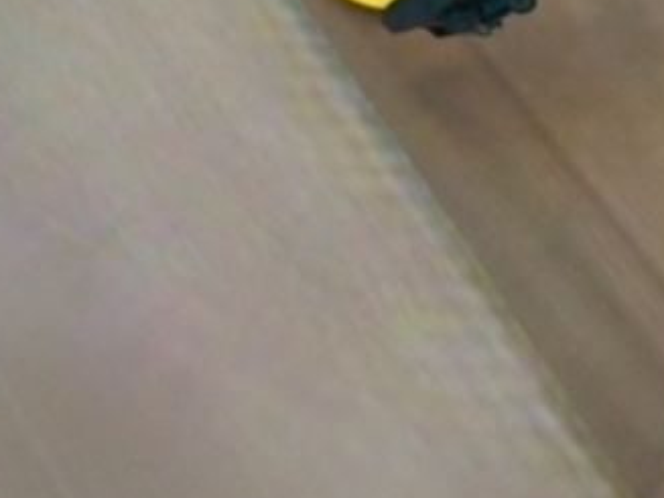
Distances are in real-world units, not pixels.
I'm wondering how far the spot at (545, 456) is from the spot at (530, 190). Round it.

18 cm

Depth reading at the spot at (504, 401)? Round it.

49 cm

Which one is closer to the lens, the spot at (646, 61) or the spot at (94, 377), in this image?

The spot at (94, 377)

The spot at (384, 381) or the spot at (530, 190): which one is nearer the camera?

The spot at (384, 381)

